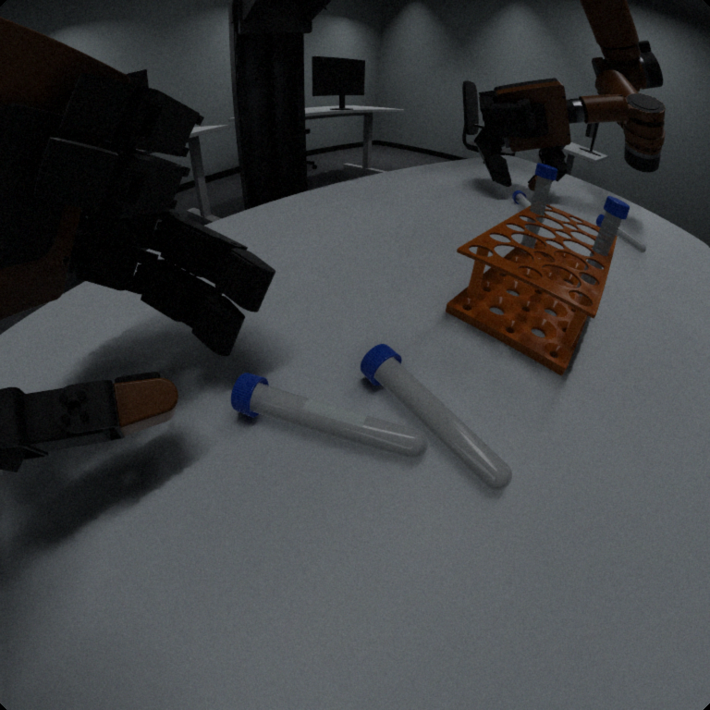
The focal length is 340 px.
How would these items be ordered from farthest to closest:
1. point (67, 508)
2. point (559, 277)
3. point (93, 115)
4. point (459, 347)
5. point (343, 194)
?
point (343, 194) → point (559, 277) → point (459, 347) → point (67, 508) → point (93, 115)

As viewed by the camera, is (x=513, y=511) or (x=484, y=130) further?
(x=484, y=130)

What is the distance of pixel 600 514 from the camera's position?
0.131 meters

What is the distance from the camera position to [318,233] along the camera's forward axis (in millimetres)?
347

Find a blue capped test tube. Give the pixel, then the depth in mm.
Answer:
[351,432], 157 mm

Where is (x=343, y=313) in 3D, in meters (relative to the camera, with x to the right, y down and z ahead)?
(-0.008, -0.029, 0.244)

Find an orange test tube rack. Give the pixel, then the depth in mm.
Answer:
[558, 332], 224 mm

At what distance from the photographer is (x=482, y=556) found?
12.4 cm

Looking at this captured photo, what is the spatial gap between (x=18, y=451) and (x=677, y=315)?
0.554 m

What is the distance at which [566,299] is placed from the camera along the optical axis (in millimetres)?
175

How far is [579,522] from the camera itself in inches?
5.12

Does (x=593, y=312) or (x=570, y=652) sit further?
(x=593, y=312)

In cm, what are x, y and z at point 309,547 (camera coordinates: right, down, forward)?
(-1.9, 8.2, 12.9)

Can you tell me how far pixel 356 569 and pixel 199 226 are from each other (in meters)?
0.197

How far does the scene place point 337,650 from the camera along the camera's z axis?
0.317 feet

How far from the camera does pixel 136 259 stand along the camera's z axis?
0.176m

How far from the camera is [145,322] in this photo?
0.237 meters

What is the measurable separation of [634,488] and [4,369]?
48.3cm

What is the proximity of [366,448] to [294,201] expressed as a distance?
1.238ft
